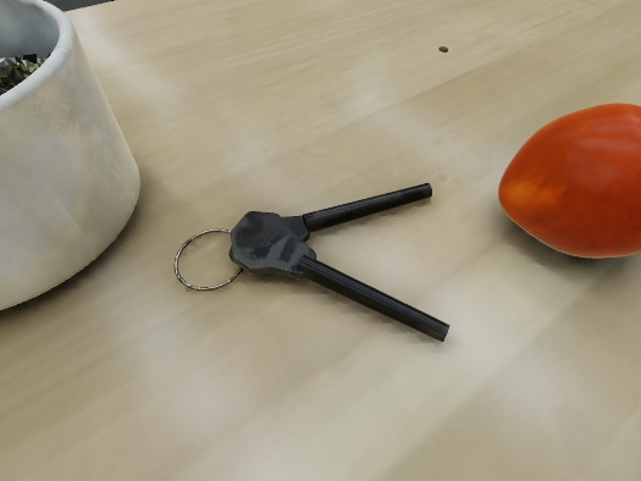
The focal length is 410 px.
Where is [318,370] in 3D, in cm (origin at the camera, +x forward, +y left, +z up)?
(10.7, 0.0, -3.3)

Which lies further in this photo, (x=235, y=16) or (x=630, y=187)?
(x=235, y=16)

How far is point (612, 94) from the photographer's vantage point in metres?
0.17

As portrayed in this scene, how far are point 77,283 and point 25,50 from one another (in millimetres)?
76

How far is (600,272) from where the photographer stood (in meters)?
0.12

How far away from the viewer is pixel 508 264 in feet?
0.40

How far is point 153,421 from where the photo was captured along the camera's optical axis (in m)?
0.10

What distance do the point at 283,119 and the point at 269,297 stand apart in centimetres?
8.4

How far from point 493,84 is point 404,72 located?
0.04m

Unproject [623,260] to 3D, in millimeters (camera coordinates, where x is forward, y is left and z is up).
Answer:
(121, -95, -6)

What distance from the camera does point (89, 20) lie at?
0.755 ft

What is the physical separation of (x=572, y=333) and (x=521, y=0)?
22.7cm

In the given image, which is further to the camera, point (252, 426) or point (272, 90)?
point (272, 90)

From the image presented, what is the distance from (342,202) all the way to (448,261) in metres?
0.04

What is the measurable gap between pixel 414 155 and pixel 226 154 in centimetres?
7.3

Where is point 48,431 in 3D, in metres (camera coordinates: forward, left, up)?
(0.103, 0.062, -0.043)

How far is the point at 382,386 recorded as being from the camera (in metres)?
0.10

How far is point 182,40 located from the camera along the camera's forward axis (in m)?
0.21

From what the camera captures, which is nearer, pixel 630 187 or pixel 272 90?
pixel 630 187

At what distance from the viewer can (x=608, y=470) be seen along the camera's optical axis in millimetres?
90

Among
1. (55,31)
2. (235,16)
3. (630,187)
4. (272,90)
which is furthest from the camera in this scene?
(235,16)

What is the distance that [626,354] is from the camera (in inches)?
4.11

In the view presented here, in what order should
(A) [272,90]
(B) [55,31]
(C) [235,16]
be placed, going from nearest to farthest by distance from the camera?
(B) [55,31], (A) [272,90], (C) [235,16]
